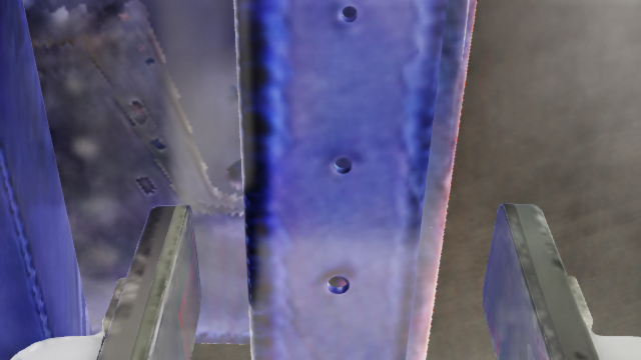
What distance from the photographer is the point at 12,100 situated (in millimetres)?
132

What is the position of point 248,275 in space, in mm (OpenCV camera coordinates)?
(-11, 14, 109)

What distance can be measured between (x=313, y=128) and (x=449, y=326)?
149 millimetres

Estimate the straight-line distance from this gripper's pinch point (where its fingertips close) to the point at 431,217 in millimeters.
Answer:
43

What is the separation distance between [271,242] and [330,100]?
0.94 inches

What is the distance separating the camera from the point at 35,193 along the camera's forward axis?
14.4cm

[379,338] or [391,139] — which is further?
[379,338]

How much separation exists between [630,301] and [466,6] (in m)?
0.130

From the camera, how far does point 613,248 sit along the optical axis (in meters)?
0.211

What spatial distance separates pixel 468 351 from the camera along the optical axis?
234 millimetres

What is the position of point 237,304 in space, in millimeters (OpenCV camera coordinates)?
(-25, 37, 220)

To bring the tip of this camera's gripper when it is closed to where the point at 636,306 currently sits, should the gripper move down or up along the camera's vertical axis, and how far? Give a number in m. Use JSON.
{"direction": "down", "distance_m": 0.028}

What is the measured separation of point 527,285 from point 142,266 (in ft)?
0.172

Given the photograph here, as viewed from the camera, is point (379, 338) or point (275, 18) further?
point (379, 338)

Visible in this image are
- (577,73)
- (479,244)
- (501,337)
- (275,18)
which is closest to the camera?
(275,18)

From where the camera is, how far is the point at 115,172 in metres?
0.194

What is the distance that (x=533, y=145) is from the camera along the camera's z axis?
0.192 metres

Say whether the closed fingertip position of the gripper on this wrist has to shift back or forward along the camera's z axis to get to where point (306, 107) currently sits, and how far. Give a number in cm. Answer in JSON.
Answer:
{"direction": "back", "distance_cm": 3.1}

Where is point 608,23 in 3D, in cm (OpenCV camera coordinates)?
(6.8, -3.7, 17.4)

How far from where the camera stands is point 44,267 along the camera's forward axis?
0.488 ft

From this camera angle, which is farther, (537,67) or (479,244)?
(479,244)

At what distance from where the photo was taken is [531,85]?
0.183 meters

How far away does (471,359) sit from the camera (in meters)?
0.236

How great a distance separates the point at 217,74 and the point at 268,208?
0.277 ft

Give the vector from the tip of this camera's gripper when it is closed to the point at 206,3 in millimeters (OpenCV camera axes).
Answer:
(-30, -51, 45)

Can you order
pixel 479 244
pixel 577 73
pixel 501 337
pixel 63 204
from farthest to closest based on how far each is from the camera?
pixel 479 244 → pixel 577 73 → pixel 63 204 → pixel 501 337
